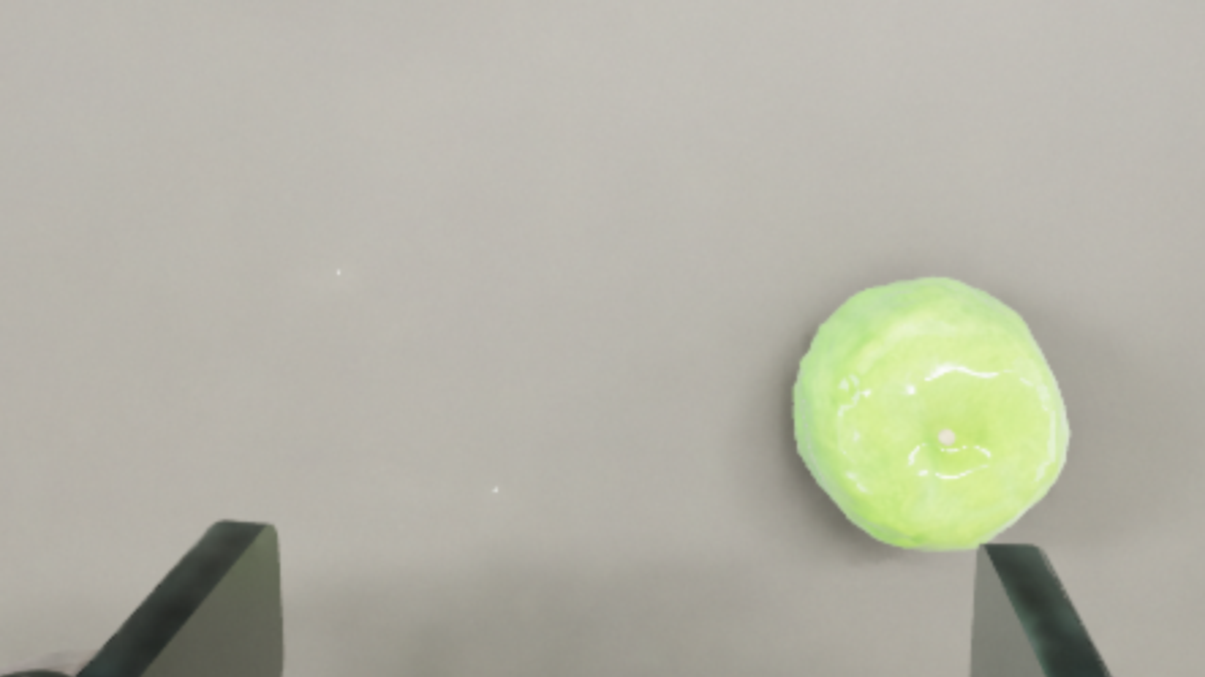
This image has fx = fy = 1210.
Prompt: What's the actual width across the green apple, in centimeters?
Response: 7.0cm

